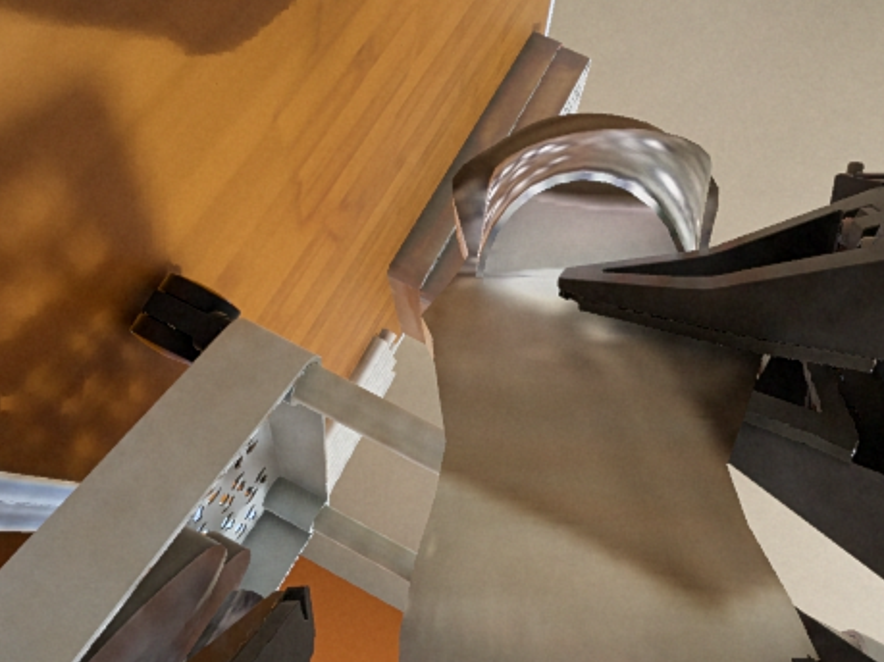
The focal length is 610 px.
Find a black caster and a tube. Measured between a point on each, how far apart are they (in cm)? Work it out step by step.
Black caster: pixel (174, 333), depth ≈ 23.7 cm
Tube: pixel (359, 412), depth ≈ 22.5 cm
Difference across the image ≈ 8.0 cm
Depth difference = 23.7 - 22.5 = 1.2 cm
Distance = √(difference across the image² + depth difference²) = √(8.0² + 1.2²) = 8.1 cm
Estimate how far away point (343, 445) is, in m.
0.625
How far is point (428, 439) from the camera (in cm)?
22.3
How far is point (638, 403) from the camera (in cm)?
9.8
